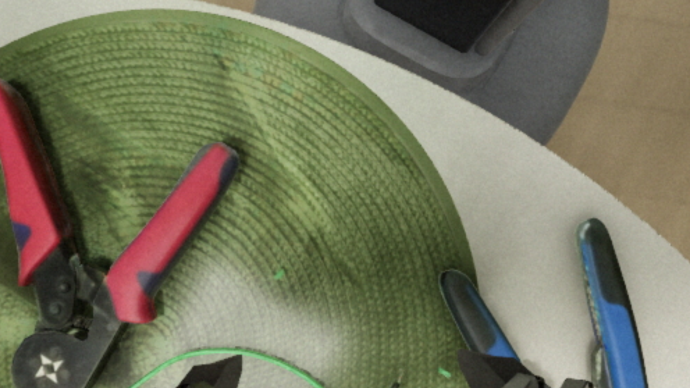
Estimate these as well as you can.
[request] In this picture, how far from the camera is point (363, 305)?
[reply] roughly 0.285 metres
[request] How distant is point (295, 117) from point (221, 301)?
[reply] roughly 0.115 metres
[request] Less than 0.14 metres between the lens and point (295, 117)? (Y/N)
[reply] N
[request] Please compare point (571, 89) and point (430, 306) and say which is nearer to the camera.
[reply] point (430, 306)
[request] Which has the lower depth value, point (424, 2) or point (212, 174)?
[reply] point (212, 174)
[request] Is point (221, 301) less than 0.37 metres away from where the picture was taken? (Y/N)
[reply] Y
